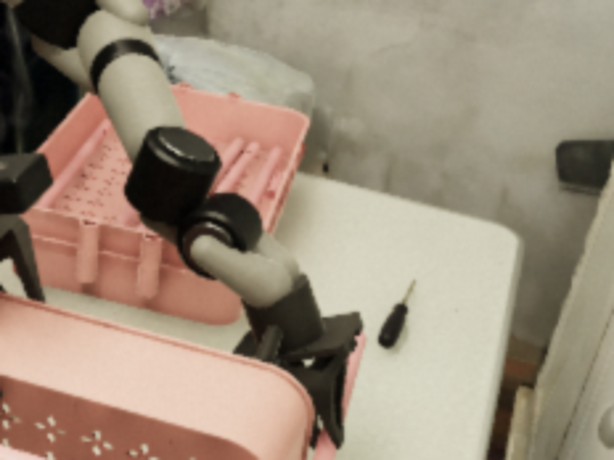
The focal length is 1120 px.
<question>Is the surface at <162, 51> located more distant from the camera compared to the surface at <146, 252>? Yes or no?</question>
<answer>yes</answer>
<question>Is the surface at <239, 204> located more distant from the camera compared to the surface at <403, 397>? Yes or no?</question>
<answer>no</answer>
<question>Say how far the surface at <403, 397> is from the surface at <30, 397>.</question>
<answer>~59 cm</answer>
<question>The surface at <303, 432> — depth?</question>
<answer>Estimated at 72 cm.</answer>
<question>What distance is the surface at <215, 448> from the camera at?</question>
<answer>It's about 66 cm away.</answer>
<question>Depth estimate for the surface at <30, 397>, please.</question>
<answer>Close to 67 cm.</answer>
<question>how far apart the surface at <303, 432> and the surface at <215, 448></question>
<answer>Straight line: 8 cm.</answer>
